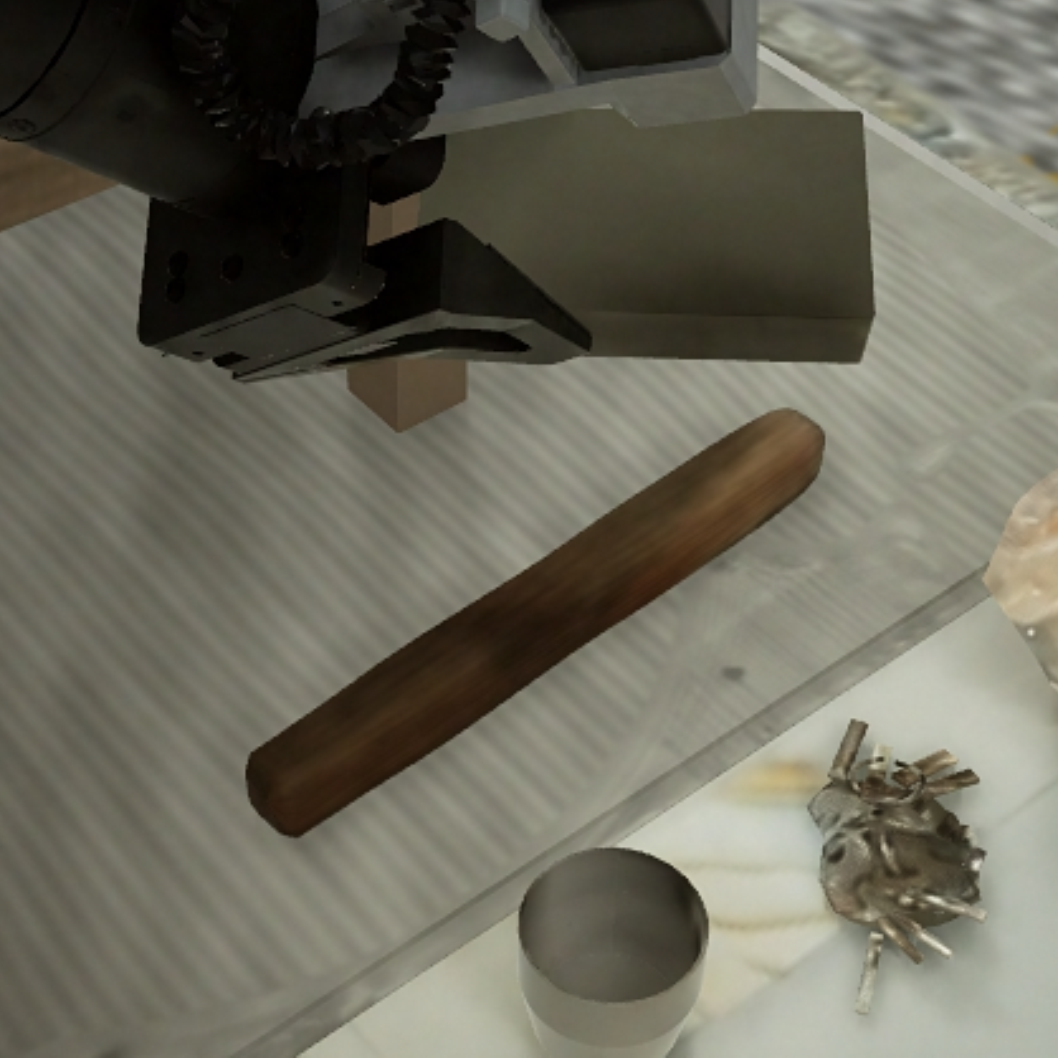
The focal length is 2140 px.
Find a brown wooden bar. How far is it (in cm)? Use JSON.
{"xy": [654, 555], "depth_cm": 86.9}
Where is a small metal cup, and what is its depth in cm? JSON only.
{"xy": [601, 927], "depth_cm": 76.2}
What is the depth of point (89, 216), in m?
1.06
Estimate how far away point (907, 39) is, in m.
1.24
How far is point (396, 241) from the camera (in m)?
0.45
